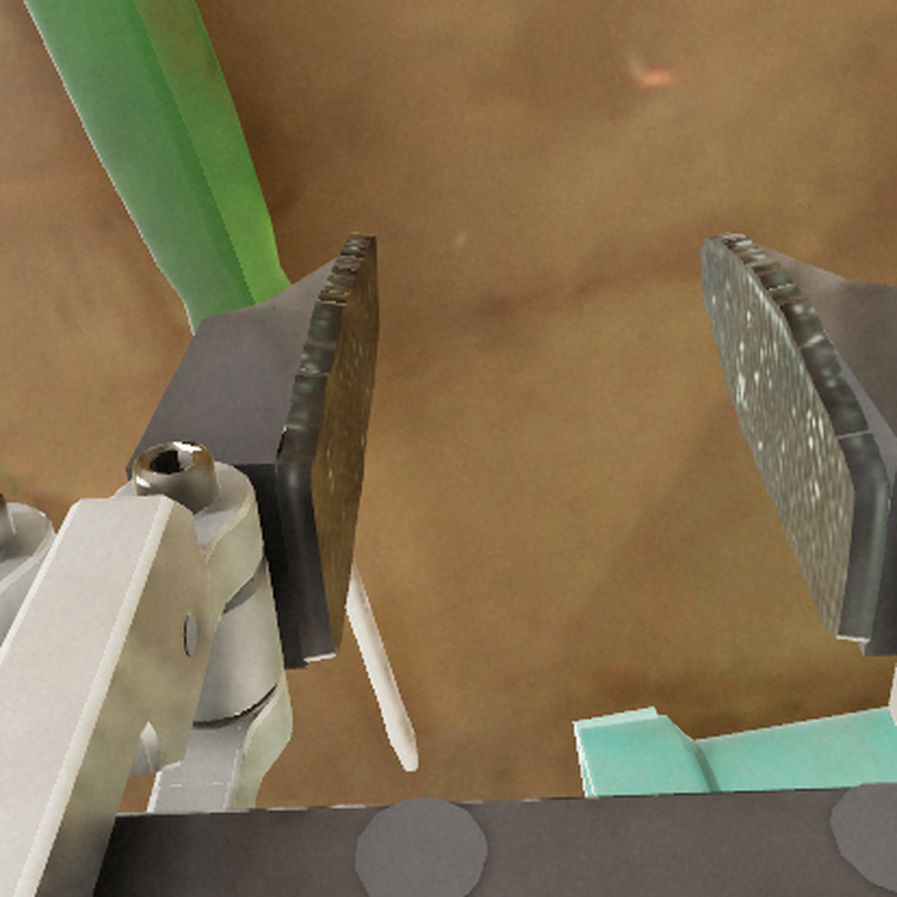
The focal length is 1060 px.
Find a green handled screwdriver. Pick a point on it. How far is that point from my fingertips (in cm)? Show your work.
Where the fingertips would meet: at (537, 263), depth ≈ 13.3 cm
Green handled screwdriver: at (120, 46), depth ≈ 15.8 cm
Forward = object depth − fingertip depth = 15.8 − 13.3 = 2.5 cm
Right of the fingertips ≈ -6.0 cm
Down from the fingertips ≈ -3.5 cm
Total distance = √(forward² + right² + down²) = √(2.5² + (-6.0)² + (-3.5)²) = 7.4 cm
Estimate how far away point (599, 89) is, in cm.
18.5
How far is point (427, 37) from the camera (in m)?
0.181
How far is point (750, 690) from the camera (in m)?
0.242
